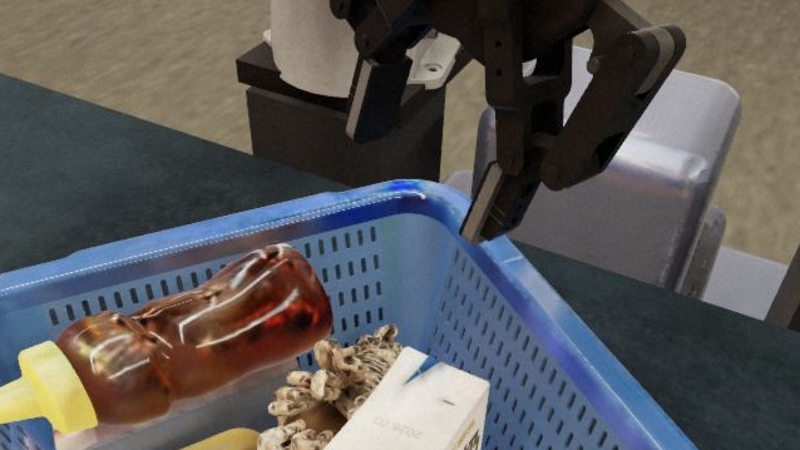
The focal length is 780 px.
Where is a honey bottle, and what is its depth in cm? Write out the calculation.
Pixel: (141, 376)
Endpoints: (82, 383), (321, 285)
Apparent size = sqrt((321 - 82)**2 + (383 - 285)**2) = 258 px
Real size ~ 10.8 cm
Distance = focal length * real size / apparent size = 780 * 10.8 / 258 = 32.7 cm
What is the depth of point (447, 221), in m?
0.412
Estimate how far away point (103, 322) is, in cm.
31.1
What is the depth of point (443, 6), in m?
0.274
